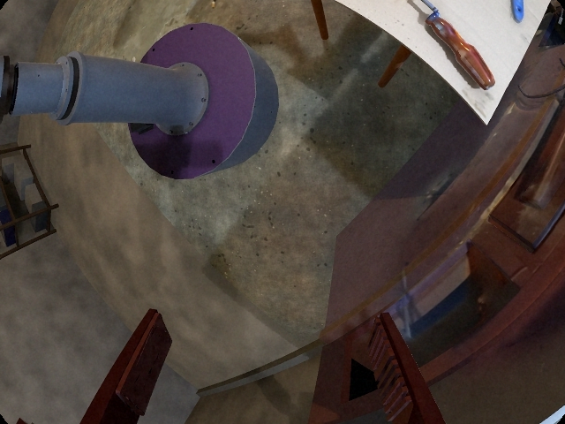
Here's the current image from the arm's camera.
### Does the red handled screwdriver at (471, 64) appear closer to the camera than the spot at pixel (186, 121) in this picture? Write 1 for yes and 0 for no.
1

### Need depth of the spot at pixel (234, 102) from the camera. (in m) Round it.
I'd say 0.65 m.

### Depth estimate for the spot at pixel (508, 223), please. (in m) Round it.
It's 0.23 m away.

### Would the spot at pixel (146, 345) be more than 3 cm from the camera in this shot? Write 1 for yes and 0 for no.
1

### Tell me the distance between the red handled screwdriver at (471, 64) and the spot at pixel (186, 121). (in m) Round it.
I'd say 0.73 m.

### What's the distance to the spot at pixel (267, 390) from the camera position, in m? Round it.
About 1.21 m from the camera.

